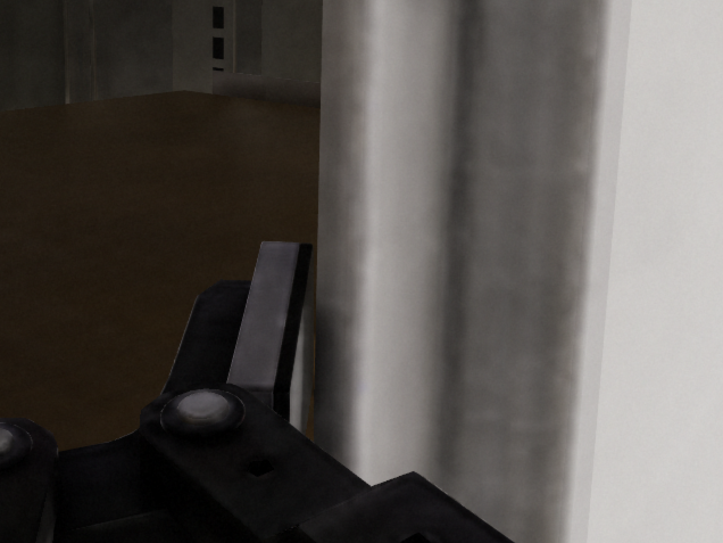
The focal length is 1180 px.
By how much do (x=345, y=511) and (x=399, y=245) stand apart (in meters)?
0.052

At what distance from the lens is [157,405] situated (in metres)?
0.111

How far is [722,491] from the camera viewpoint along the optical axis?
0.214 meters

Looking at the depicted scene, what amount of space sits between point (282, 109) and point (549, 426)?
78.3cm

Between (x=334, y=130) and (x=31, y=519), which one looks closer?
(x=31, y=519)

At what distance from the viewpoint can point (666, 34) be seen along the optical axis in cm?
14.9

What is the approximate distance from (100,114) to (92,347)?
51.1 cm

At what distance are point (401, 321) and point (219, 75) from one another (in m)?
0.867

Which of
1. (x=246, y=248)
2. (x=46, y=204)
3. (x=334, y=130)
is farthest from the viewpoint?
(x=46, y=204)

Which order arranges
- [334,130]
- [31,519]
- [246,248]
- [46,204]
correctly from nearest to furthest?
[31,519]
[334,130]
[246,248]
[46,204]

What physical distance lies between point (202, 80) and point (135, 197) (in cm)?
42.0

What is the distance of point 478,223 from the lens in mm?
146

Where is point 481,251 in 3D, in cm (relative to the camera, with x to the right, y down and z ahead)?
(1.5, -0.3, 14.6)

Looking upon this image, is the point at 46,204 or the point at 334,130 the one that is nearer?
the point at 334,130

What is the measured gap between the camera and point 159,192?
1.992 ft

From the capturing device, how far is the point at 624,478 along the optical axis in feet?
0.540

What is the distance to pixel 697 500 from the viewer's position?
200 millimetres

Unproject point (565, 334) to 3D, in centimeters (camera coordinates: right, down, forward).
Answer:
(2.4, 0.7, 14.2)

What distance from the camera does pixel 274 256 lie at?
0.473 feet

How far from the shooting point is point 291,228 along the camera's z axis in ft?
1.777

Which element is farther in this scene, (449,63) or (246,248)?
(246,248)

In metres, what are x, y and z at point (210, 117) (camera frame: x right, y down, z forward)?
(-0.110, -0.112, 0.860)

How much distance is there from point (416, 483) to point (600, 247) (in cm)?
5.8
